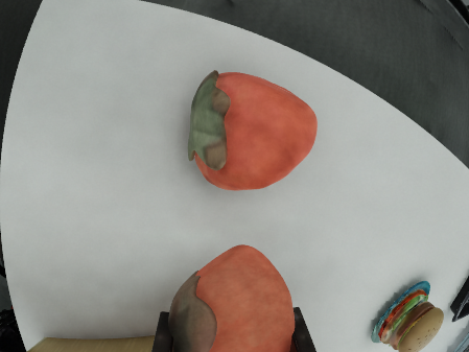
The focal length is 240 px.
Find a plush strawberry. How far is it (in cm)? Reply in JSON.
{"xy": [279, 126], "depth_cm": 7.6}
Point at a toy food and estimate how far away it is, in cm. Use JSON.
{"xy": [396, 339], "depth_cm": 14.3}
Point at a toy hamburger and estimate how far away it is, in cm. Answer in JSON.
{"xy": [411, 333], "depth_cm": 13.1}
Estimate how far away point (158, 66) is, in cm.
12.5
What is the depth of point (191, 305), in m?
0.070
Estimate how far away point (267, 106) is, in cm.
7.8
